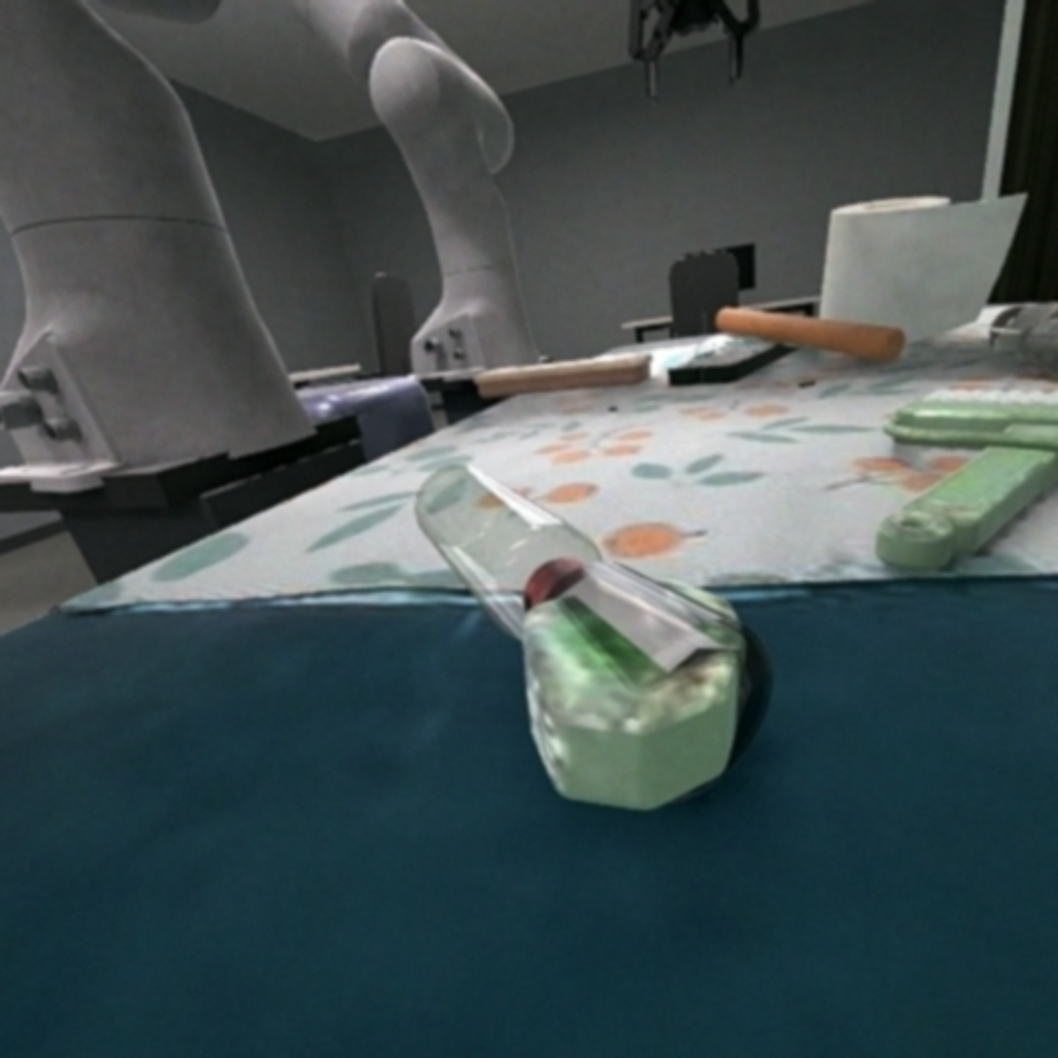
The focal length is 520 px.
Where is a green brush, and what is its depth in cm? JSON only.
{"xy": [995, 486], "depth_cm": 13.2}
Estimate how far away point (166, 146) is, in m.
0.306
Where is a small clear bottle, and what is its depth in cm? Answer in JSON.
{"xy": [479, 541], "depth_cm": 11.3}
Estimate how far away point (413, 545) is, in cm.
17.9
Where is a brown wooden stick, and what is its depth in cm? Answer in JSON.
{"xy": [823, 333], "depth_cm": 47.5}
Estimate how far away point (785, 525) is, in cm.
15.4
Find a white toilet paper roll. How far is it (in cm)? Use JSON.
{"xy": [937, 256], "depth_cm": 44.7}
